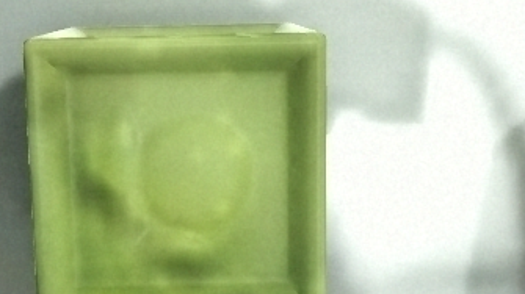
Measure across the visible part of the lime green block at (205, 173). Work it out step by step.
Actual span ≈ 5.3 cm
Edges: (30, 177), (325, 171)
Span in the image = √((325 − 30)² + (177 − 171)²) = 295 px
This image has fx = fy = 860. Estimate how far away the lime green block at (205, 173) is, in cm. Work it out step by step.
Distance from the camera = focal length × actual span / span in the image = 860 × 5.3 / 295 = 15.5 cm
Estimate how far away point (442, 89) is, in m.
0.207
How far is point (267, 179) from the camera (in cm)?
15.9
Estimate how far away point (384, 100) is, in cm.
20.7
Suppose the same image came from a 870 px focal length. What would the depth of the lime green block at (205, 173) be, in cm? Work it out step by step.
Distance from the camera = focal length × actual span / span in the image = 870 × 5.3 / 295 = 15.6 cm
